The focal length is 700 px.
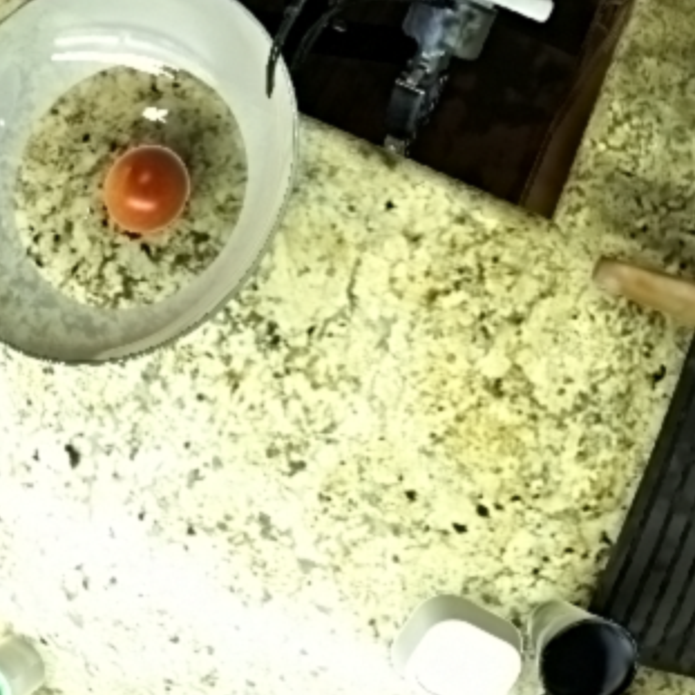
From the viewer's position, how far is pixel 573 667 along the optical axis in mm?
459

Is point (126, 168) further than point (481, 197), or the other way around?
point (481, 197)

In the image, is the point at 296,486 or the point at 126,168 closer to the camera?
the point at 126,168

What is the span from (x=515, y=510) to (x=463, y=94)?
1201 millimetres

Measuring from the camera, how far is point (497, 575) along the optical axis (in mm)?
512

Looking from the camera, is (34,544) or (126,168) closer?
(126,168)

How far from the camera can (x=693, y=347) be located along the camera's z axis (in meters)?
0.51

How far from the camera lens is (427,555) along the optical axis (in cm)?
51.6

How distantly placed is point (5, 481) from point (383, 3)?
1.40 m

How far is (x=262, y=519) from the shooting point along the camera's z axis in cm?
52.4

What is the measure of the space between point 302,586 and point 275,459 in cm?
10.0

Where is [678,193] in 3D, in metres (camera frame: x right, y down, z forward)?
(0.279, -0.125, 0.530)

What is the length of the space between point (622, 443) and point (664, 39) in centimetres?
36.9

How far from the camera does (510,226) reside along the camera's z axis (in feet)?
1.75

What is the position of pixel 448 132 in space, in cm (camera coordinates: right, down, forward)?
(21.8, -47.5, 147.7)

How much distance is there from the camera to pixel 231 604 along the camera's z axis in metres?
0.52

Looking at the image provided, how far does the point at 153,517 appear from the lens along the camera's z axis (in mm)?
527

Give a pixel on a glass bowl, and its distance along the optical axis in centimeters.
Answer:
(88,48), 51.0 centimeters
